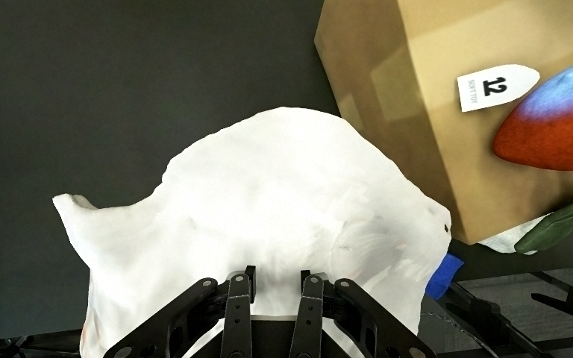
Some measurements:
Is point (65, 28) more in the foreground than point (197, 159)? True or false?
false
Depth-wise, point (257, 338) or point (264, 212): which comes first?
point (257, 338)
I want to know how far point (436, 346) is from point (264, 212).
approx. 146.4 cm
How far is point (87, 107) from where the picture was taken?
approx. 45.7 cm
